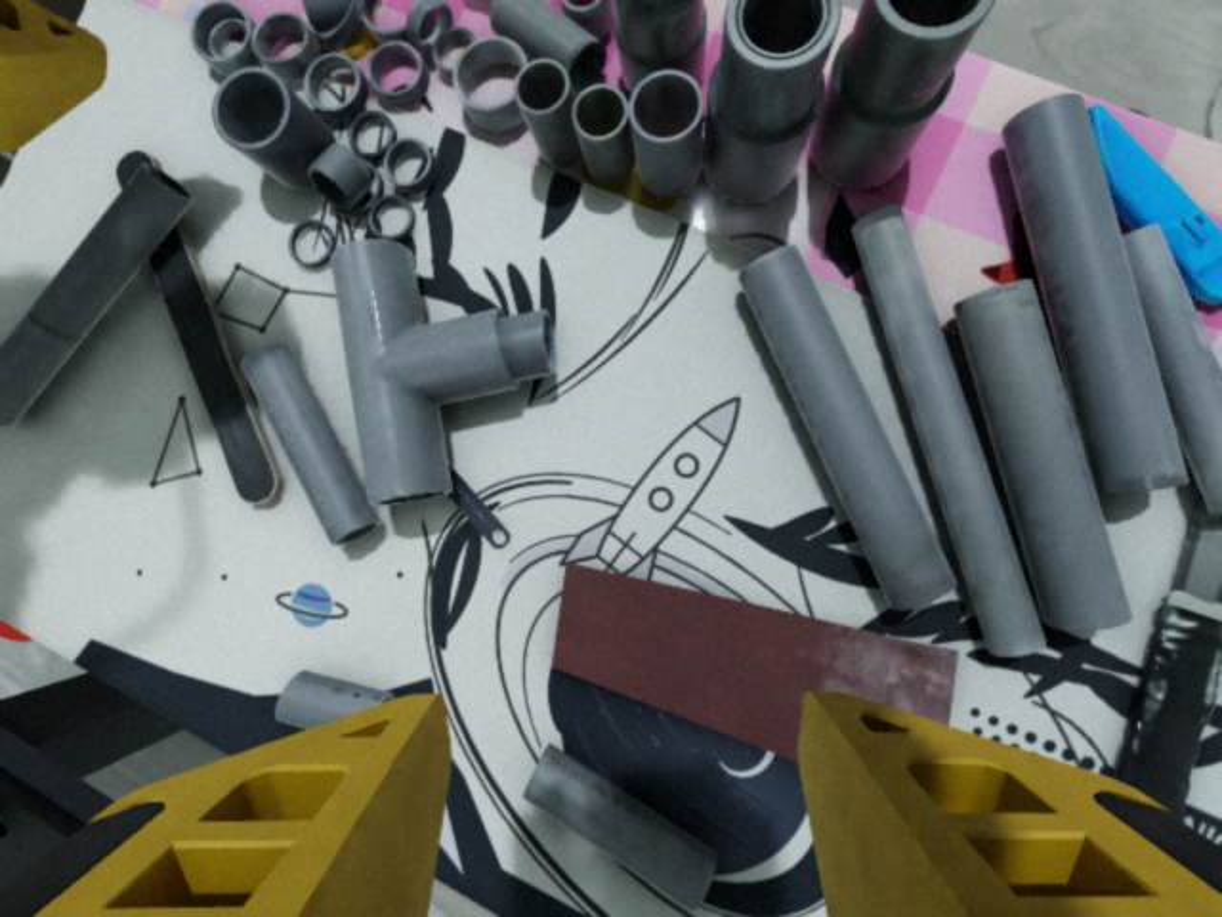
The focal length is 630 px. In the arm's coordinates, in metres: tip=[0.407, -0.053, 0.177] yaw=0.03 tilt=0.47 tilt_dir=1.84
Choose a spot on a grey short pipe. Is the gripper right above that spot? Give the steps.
Grey short pipe: at (554, 795)
Spot straight below the gripper: (668, 563)
Error right in the picture ≈ -0.043 m
Error up in the picture ≈ -0.086 m
Picture right, in the arm's axes = (cos(yaw), sin(yaw)) = (cos(0.03), sin(0.03)) = (1.000, 0.030)
Picture up, in the arm's axes = (-sin(yaw), cos(yaw)) = (-0.030, 1.000)
Move = error right × picture right + error up × picture up = -0.043 × (1.000, 0.030) + (-0.086) × (-0.030, 1.000) = (-0.040, -0.087) m
Target = tip + move = (0.407, -0.053) + (-0.040, -0.087) = (0.367, -0.140) m
Length of the move = √((-0.040)² + (-0.087)²) = 0.096 m
Lined up (within 0.02 m)? 0.096 ≥ 0.02, so no
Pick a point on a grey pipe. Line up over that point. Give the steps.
Grey pipe: at (289, 400)
Spot straight below the gripper: (668, 563)
Error right in the picture ≈ -0.157 m
Error up in the picture ≈ 0.069 m
Picture right, in the arm's axes = (cos(yaw), sin(yaw)) = (cos(0.03), sin(0.03)) = (1.000, 0.030)
Picture up, in the arm's axes = (-sin(yaw), cos(yaw)) = (-0.030, 1.000)
Move = error right × picture right + error up × picture up = -0.157 × (1.000, 0.030) + 0.069 × (-0.030, 1.000) = (-0.159, 0.064) m
Target = tip + move = (0.407, -0.053) + (-0.159, 0.064) = (0.248, 0.011) m
Length of the move = √((-0.159)² + 0.064²) = 0.171 m
Lined up before moving (within 0.02 m)? 0.171 ≥ 0.02, so no
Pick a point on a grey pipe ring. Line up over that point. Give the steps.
Grey pipe ring: at (468, 71)
Spot straight below the gripper: (668, 563)
Error right in the picture ≈ -0.086 m
Error up in the picture ≈ 0.215 m
Picture right, in the arm's axes = (cos(yaw), sin(yaw)) = (cos(0.03), sin(0.03)) = (1.000, 0.030)
Picture up, in the arm's axes = (-sin(yaw), cos(yaw)) = (-0.030, 1.000)
Move = error right × picture right + error up × picture up = -0.086 × (1.000, 0.030) + 0.215 × (-0.030, 1.000) = (-0.092, 0.212) m
Target = tip + move = (0.407, -0.053) + (-0.092, 0.212) = (0.315, 0.159) m
Length of the move = √((-0.092)² + 0.212²) = 0.231 m
Lined up before moving (within 0.02 m)? 0.231 ≥ 0.02, so no
